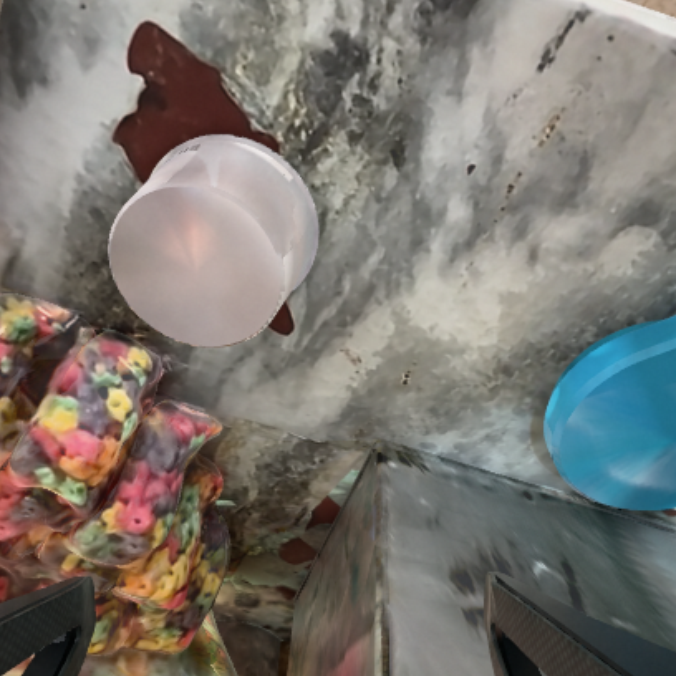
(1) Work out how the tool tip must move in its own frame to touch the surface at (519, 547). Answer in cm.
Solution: Right by 13.8 cm; down by 10.7 cm; forward by 20.4 cm
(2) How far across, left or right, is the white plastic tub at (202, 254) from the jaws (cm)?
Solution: Left by 5.4 cm
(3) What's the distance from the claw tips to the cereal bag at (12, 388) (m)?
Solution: ~0.273 m
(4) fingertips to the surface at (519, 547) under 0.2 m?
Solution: No
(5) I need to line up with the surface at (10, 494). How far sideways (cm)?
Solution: Left by 18.8 cm
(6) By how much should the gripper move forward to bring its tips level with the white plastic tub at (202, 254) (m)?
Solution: ~0.132 m
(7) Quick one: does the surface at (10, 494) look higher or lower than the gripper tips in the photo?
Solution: Higher
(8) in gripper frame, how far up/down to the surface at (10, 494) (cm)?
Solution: Down by 5.4 cm
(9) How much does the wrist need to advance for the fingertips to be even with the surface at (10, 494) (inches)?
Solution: ~6.9 in
